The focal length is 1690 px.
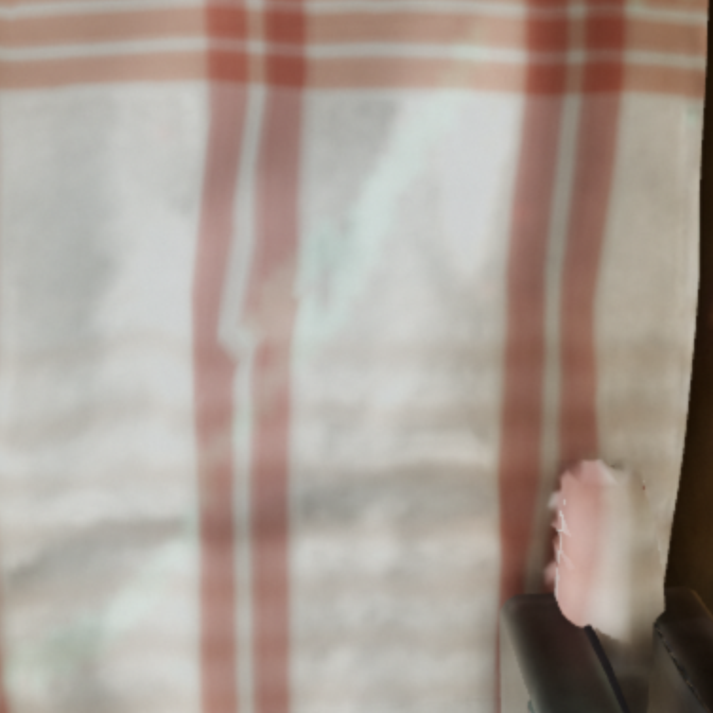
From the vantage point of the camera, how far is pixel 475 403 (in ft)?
0.530

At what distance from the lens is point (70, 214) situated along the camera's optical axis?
0.156m

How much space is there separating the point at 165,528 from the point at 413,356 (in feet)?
0.097

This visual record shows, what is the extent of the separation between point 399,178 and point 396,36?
13 millimetres

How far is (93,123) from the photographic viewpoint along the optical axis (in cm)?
15.4

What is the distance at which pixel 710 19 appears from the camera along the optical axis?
0.535ft

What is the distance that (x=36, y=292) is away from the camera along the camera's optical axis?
157 mm

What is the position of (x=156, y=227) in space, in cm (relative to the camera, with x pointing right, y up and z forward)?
(-1.8, 1.2, 15.6)

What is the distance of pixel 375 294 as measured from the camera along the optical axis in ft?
0.521

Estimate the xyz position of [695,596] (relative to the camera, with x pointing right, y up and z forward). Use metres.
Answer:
(0.033, -0.023, 0.163)

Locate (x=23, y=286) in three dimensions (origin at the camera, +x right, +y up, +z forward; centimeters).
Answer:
(-3.1, 0.6, 15.7)

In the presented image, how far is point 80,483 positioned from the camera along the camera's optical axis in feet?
0.533

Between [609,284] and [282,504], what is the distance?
0.038 metres

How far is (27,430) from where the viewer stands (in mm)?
161

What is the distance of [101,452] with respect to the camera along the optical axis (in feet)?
0.530
